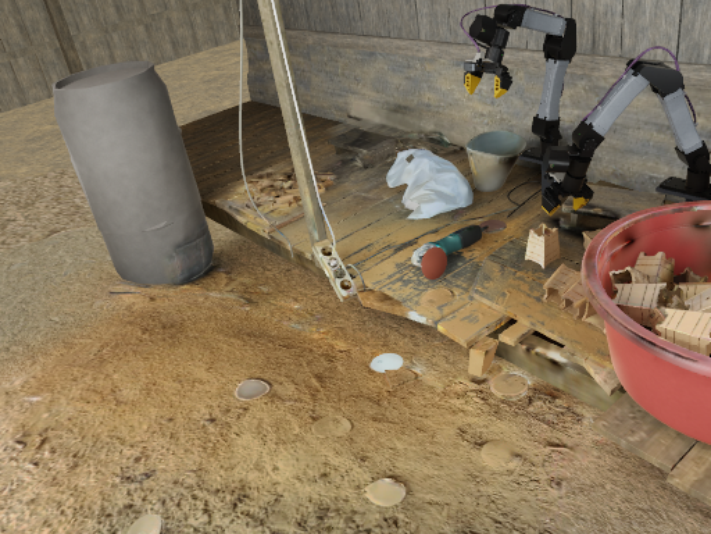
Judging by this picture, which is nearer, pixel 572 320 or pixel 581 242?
pixel 572 320

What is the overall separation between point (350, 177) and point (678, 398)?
1.869 meters

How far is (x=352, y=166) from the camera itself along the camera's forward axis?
3094mm

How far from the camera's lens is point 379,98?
11.054 feet

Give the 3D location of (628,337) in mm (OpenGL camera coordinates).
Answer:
(558, -143, -1357)

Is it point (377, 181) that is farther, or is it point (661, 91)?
point (377, 181)

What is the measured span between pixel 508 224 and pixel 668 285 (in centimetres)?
74.4

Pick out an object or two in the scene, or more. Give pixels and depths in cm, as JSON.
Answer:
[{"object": "wooden beam", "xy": [272, 38], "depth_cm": 194.1}, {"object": "white plastic bag", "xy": [449, 193], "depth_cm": 249.7}]

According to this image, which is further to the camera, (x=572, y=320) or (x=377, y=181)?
(x=377, y=181)

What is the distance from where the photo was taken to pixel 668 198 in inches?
92.11

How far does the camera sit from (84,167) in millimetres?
2491

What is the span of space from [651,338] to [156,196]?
1877 millimetres

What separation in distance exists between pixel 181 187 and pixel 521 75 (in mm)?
1433

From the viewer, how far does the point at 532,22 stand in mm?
2056

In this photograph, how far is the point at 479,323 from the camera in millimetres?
1905

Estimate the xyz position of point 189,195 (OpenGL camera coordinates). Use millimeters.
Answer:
(-670, 289, -2678)

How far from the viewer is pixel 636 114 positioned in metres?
2.353

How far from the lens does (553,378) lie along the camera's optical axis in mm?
1831
